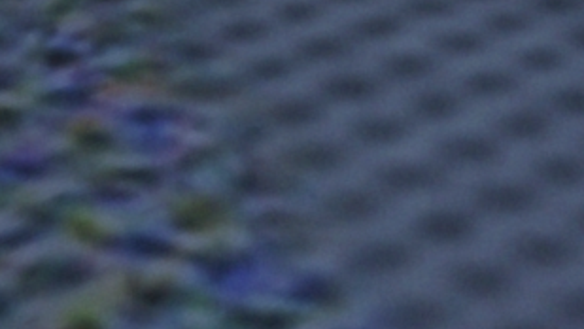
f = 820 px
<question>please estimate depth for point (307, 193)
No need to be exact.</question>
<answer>~9 cm</answer>
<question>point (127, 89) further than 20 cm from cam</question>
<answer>No</answer>
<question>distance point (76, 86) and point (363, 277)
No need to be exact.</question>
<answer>~4 cm</answer>
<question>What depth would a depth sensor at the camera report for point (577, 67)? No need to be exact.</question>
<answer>~9 cm</answer>
